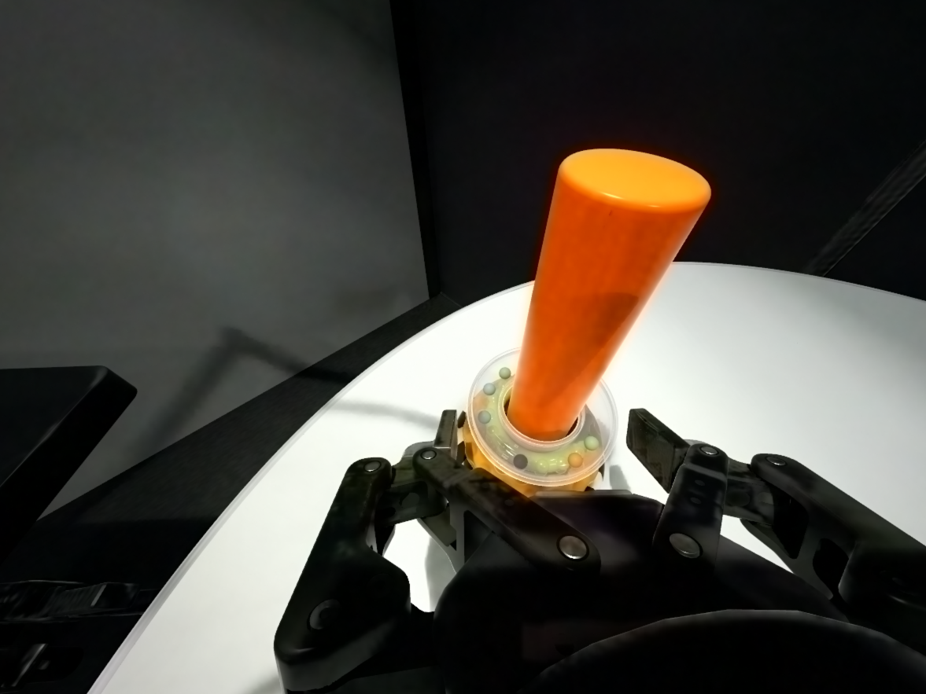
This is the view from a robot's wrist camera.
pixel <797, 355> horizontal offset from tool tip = 276 millimeters right
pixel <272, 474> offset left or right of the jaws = 178 millimeters left
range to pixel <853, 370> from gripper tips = 335 millimeters
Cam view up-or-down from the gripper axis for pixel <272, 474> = down
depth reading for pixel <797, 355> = 297 millimeters
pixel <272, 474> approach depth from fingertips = 34 millimeters
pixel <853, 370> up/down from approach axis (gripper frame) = 12 millimeters down
